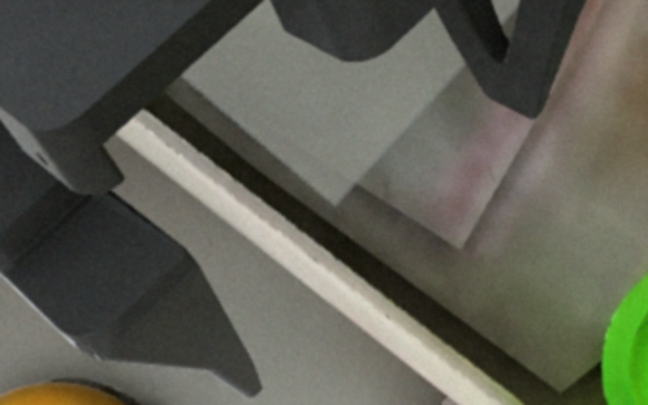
* **the point at x=481, y=224 depth (from camera):** 369 mm
* **the point at x=24, y=290 depth (from camera):** 172 mm
* **the point at x=53, y=346 depth (from camera):** 498 mm
